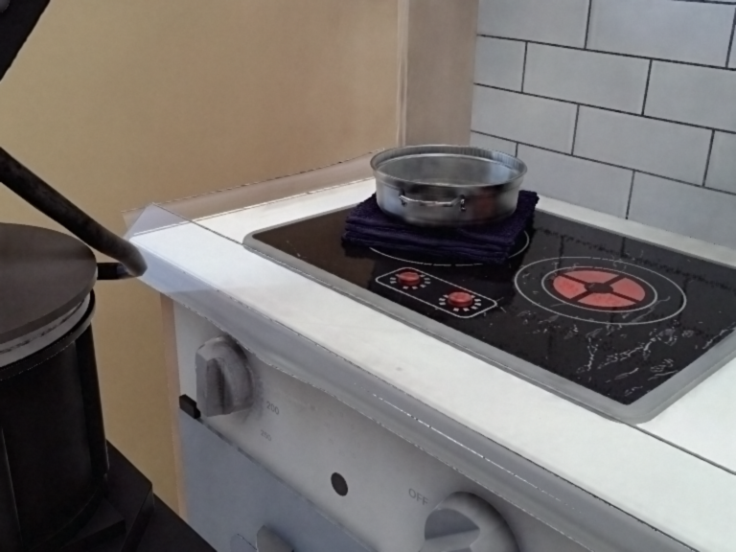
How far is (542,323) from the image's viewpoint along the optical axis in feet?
1.339

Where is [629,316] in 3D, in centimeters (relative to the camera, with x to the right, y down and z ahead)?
(13.2, 2.1, 41.7)

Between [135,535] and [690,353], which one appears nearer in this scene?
[135,535]

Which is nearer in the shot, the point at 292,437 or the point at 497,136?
the point at 292,437

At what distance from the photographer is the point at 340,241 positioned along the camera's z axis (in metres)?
0.508

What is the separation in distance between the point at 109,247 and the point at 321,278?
0.204 meters

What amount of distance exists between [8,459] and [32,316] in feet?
0.142

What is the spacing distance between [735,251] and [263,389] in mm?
305

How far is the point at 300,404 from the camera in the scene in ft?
1.433

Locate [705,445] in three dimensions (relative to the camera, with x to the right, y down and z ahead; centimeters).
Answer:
(13.2, 6.6, 32.1)

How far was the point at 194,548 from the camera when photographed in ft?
0.891

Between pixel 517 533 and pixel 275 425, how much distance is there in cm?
16.7

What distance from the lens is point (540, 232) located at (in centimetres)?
53.1

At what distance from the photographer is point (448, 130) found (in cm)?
63.6

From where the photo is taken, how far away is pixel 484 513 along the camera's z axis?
1.127ft

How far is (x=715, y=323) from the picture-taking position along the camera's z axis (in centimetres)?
41.2

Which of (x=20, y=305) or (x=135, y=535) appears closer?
(x=20, y=305)
